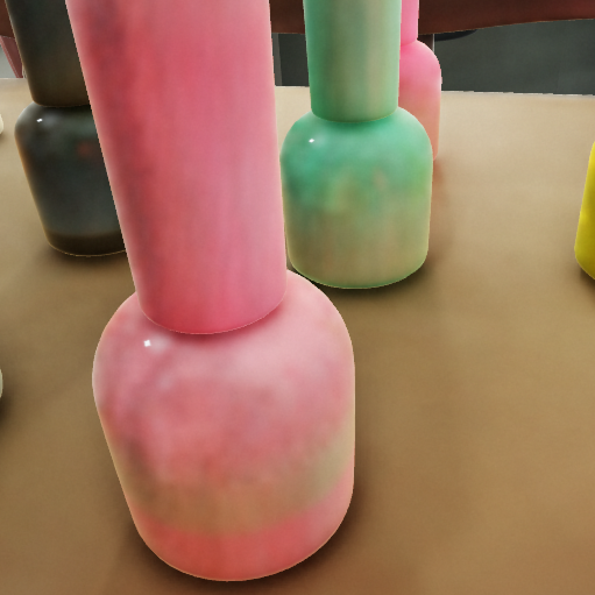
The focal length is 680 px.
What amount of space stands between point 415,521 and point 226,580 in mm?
25

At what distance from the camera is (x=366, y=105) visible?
122mm

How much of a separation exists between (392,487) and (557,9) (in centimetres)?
27.4

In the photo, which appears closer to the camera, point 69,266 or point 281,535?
point 281,535

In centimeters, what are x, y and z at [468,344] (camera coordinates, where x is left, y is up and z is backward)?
(-3.0, -0.8, -12.0)

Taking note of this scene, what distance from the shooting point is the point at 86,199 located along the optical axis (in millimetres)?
147

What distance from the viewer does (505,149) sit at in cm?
19.8

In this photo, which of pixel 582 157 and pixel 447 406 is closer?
pixel 447 406

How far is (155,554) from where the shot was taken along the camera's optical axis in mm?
87

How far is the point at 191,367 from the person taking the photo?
0.07 meters

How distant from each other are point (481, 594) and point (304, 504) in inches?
0.93

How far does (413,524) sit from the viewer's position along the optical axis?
8.8 centimetres

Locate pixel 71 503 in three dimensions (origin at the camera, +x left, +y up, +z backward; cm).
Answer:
(3.1, -2.9, -9.5)

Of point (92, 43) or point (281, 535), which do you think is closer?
point (92, 43)

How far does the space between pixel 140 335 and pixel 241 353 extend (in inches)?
0.45

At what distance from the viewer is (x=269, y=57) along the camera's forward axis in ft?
0.20

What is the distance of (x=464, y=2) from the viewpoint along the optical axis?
316 mm
